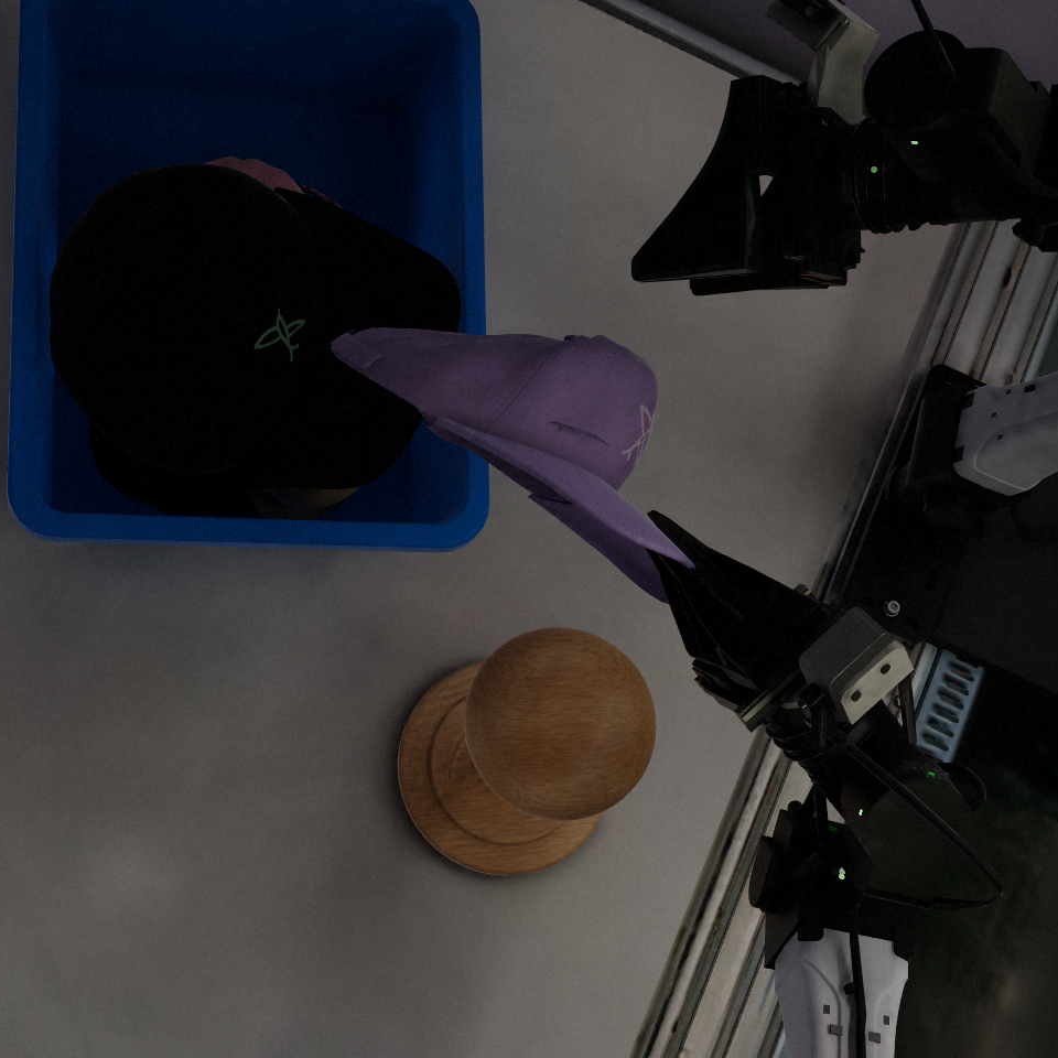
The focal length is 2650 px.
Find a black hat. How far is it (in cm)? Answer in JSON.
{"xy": [224, 392], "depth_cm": 167.4}
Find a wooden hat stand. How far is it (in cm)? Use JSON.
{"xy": [509, 770], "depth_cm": 160.9}
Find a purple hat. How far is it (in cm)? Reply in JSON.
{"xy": [522, 408], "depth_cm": 142.9}
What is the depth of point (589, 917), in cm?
180.0
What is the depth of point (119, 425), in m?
1.704
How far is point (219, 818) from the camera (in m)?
1.766
